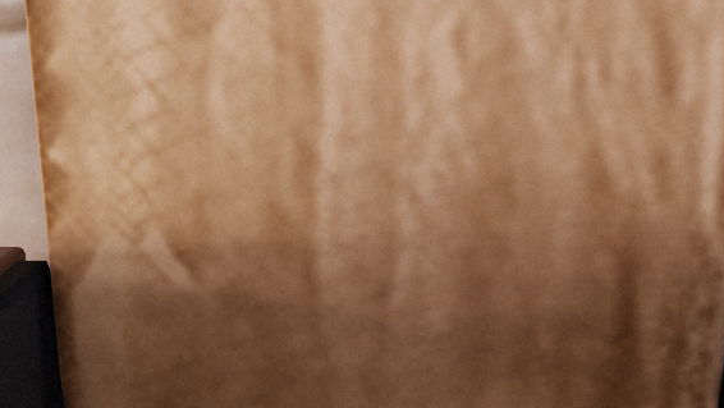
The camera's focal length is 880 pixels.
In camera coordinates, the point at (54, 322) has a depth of 0.060 m.
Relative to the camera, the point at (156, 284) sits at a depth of 0.058 m.
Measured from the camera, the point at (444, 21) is 0.053 m away.
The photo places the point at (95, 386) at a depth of 0.060 m.
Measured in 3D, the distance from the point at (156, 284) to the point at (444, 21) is 0.025 m.
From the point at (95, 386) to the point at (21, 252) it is 0.011 m.
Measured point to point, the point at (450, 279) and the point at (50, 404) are 0.029 m apart.
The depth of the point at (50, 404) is 0.060 m.
